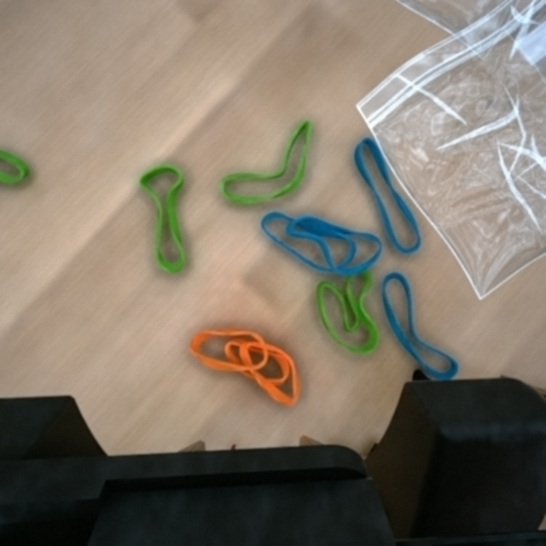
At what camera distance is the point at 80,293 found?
8.41 inches

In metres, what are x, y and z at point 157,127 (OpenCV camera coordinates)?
(-0.074, -0.093, 0.222)

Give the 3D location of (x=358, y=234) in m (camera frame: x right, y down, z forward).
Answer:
(0.055, -0.025, 0.223)

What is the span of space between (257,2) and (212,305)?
0.667ft

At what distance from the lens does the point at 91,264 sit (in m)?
0.215

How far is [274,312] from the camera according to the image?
0.728 feet

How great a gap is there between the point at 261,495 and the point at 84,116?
0.249 meters

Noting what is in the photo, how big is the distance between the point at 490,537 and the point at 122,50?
27.9 centimetres

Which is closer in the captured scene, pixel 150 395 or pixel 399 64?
pixel 150 395

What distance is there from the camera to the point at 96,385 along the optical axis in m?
0.212

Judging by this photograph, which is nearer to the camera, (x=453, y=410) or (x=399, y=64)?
(x=453, y=410)

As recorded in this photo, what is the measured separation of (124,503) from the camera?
1.41 inches

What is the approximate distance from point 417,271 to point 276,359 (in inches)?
4.31

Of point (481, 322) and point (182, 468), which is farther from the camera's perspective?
point (481, 322)

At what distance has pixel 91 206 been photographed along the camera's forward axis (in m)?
0.216

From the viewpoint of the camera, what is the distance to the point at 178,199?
22.1 cm

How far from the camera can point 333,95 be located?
0.231 metres

